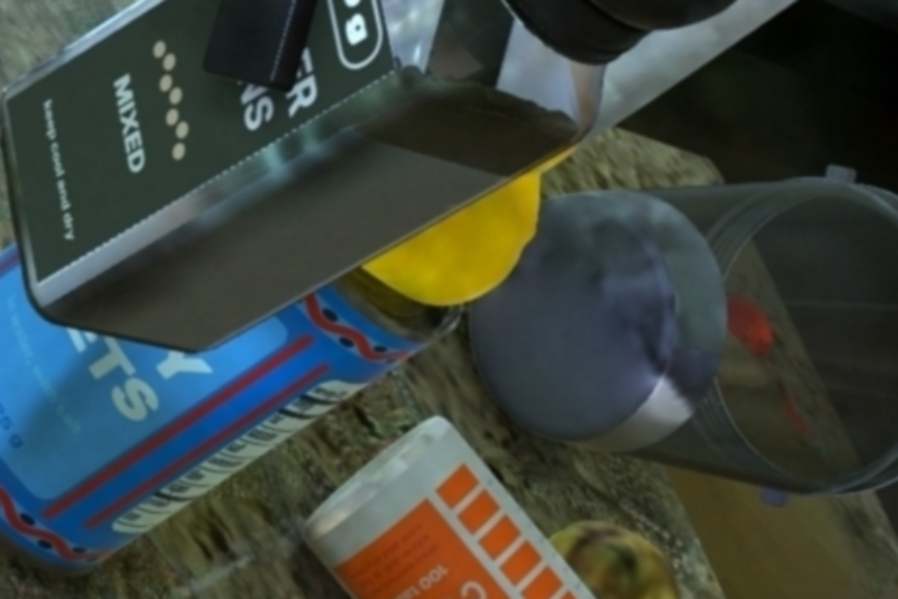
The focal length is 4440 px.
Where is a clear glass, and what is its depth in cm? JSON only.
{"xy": [756, 328], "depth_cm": 129.6}
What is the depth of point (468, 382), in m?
1.30
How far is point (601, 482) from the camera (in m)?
1.34
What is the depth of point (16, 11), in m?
1.19
